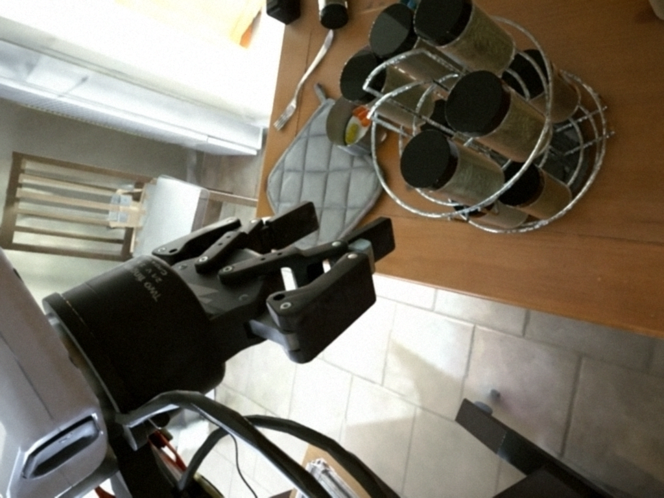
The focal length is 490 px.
1. How far is the silver spice stand at (571, 138) from where the picture was taken (inches)?
I'd say 20.3 inches.
2. Which sits closer to the camera, pixel (368, 354) or pixel (385, 176), in this frame?
Pixel (385, 176) is closer.
3. Looking at this photo, is pixel (304, 227) or pixel (515, 490) farther from where the picture was taken?
Pixel (515, 490), it's more distant.
4. Find the depth of pixel (277, 403). (in inches)
The camera is 83.8 inches from pixel (277, 403).
5. Distance of pixel (387, 410) from the lens (inches)?
It's 67.7 inches away.
6. the depth at pixel (498, 435) (inches)?
Depth: 51.4 inches.
